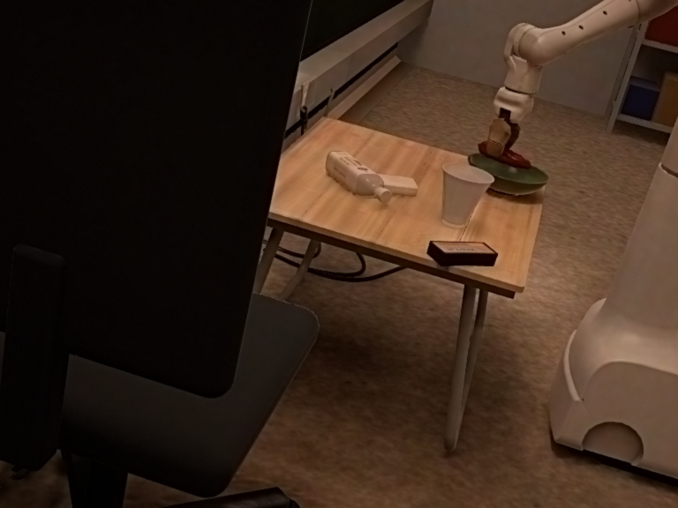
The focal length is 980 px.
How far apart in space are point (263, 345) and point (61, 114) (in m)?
0.515

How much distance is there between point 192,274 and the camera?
0.978m

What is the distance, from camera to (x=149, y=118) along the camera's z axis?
0.932 meters

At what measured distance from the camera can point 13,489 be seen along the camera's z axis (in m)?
1.714

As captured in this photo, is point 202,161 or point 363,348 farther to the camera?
point 363,348

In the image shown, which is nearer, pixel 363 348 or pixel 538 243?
pixel 363 348

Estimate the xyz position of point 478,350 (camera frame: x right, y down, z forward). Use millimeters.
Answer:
(365, 254, 2574)

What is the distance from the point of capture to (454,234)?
2.055 metres

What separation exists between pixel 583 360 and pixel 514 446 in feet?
0.815

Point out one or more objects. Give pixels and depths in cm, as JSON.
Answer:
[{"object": "white bottle", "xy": [350, 171], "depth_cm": 214.7}, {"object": "red pepper", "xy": [514, 159], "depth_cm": 233.8}, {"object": "plastic cup", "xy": [455, 205], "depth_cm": 205.6}]

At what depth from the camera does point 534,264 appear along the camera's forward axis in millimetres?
3294

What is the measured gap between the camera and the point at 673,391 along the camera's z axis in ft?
6.833

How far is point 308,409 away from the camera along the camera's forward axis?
2159mm

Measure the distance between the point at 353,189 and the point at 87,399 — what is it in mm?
1086

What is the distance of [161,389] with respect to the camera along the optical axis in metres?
1.206

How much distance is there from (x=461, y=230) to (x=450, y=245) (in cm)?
18.4

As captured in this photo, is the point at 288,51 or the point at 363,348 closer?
the point at 288,51

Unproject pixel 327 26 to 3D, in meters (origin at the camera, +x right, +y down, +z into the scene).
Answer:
(-0.047, -0.899, 3.863)
